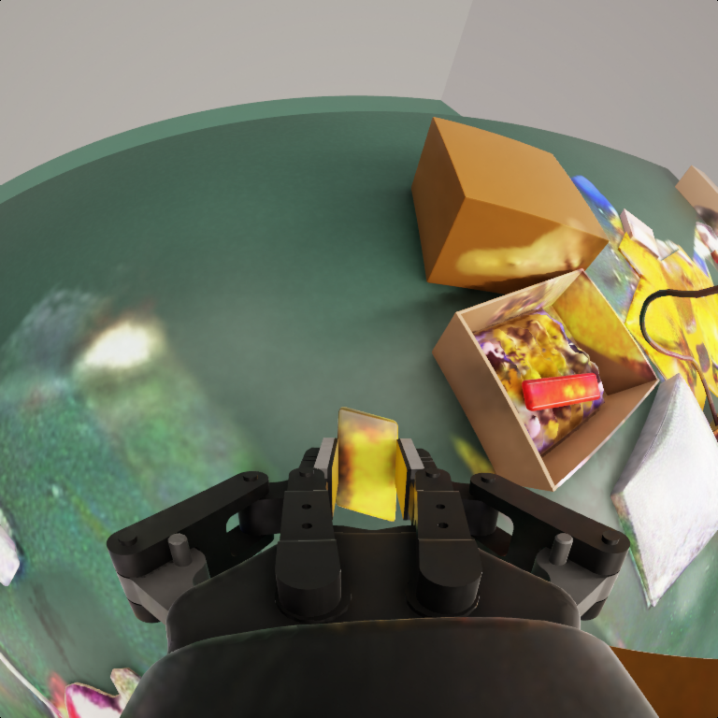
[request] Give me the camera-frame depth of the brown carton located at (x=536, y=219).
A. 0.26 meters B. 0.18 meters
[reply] A
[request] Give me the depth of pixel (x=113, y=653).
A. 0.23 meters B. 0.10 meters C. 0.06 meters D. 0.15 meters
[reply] D
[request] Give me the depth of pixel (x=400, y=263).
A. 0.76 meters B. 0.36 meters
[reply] B
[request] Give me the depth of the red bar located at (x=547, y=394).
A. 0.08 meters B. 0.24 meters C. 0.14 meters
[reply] B
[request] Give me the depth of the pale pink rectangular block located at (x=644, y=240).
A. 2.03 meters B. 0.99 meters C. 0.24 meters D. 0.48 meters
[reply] D
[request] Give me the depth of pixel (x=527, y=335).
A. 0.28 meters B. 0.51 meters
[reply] A
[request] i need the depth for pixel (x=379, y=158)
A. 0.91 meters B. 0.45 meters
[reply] B
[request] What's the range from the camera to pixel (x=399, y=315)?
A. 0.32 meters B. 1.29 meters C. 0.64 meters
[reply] A
